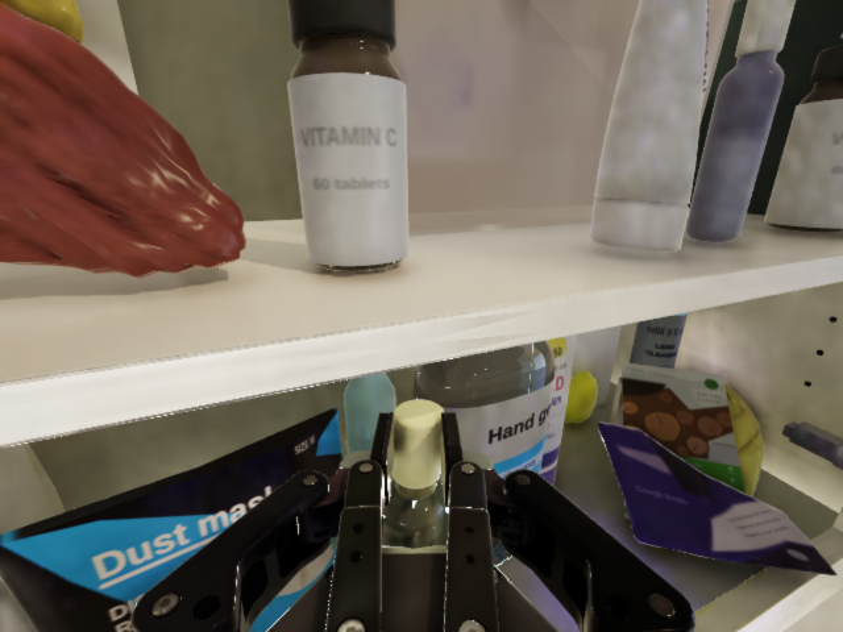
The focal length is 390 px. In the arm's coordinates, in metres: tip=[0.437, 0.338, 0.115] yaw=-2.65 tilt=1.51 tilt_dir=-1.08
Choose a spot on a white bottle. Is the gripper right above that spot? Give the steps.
White bottle: pixel (667, 102)
Spot straight below the gripper: (418, 473)
Offset right in the picture ≈ 0.106 m
Offset up in the picture ≈ 0.032 m
Picture right, in the arm's axes = (cos(yaw), sin(yaw)) = (cos(-2.65), sin(-2.65)) = (-0.882, -0.472)
Picture up, in the arm's axes = (-sin(yaw), cos(yaw)) = (0.472, -0.882)
Move = offset right × picture right + offset up × picture up = 0.106 × (-0.882, -0.472) + 0.032 × (0.472, -0.882) = (-0.078, -0.078) m
Goal = tip + move = (0.437, 0.338) + (-0.078, -0.078) = (0.359, 0.260) m
Distance to move = √((-0.078)² + (-0.078)²) = 0.110 m
Lined up (within 0.02 m)? 0.110 ≥ 0.02, so no
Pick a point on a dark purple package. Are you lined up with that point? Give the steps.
Dark purple package: pixel (653, 497)
Spot straight below the gripper: (418, 473)
Offset right in the picture ≈ 0.192 m
Offset up in the picture ≈ 0.092 m (measured in the arm's xy plane; from this camera angle, the point appears below the landing spot)
Picture right, in the arm's axes = (cos(yaw), sin(yaw)) = (cos(-2.65), sin(-2.65)) = (-0.882, -0.472)
Picture up, in the arm's axes = (-sin(yaw), cos(yaw)) = (0.472, -0.882)
Move = offset right × picture right + offset up × picture up = 0.192 × (-0.882, -0.472) + 0.092 × (0.472, -0.882) = (-0.126, -0.172) m
Goal = tip + move = (0.437, 0.338) + (-0.126, -0.172) = (0.311, 0.166) m
Distance to move = √((-0.126)² + (-0.172)²) = 0.213 m
Lined up (within 0.02 m)? 0.213 ≥ 0.02, so no
